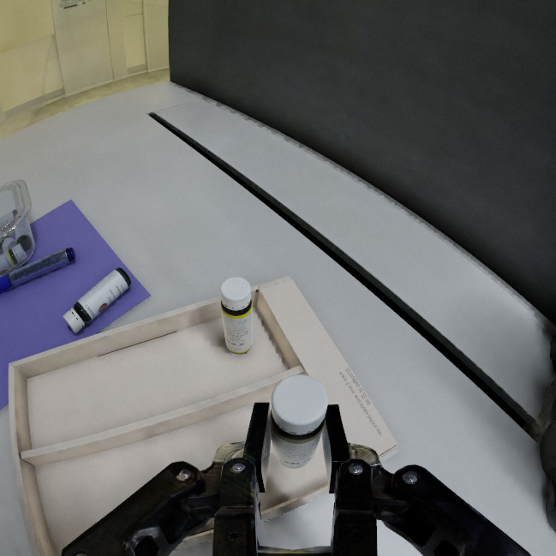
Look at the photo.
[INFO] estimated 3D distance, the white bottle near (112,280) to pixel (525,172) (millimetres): 463
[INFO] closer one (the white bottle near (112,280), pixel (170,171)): white bottle near (112,280)
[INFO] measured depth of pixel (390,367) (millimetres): 271
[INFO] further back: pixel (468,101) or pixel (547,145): pixel (468,101)
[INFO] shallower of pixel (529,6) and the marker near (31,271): pixel (529,6)
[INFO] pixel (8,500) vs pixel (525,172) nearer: pixel (8,500)
